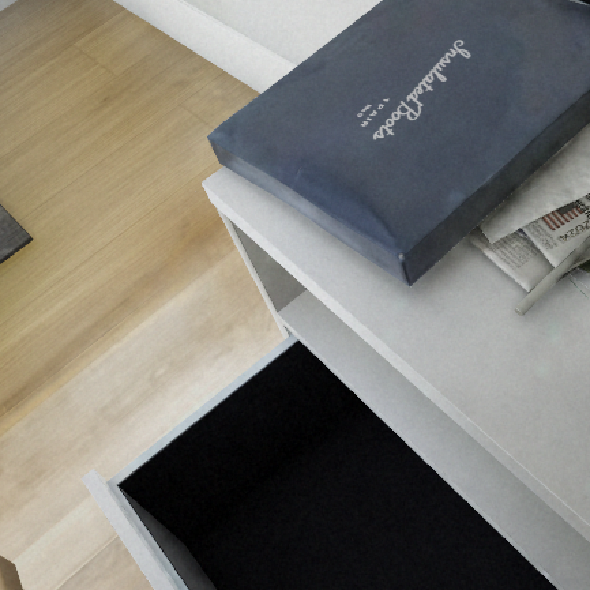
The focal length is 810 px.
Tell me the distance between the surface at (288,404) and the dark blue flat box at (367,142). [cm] 43 centimetres.
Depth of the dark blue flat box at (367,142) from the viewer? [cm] 70 centimetres.
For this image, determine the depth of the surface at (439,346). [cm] 61 centimetres.
